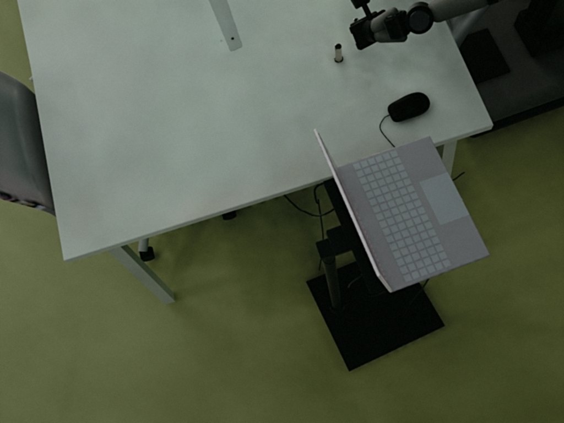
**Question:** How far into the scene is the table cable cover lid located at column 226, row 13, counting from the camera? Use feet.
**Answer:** 5.8 feet

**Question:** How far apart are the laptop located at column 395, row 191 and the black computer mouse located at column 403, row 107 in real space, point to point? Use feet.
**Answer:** 1.1 feet

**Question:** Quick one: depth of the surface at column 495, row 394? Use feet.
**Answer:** 6.8 feet

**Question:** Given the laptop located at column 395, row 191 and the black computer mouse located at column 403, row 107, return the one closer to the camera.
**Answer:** the laptop

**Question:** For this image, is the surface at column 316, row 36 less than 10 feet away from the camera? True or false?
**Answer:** true

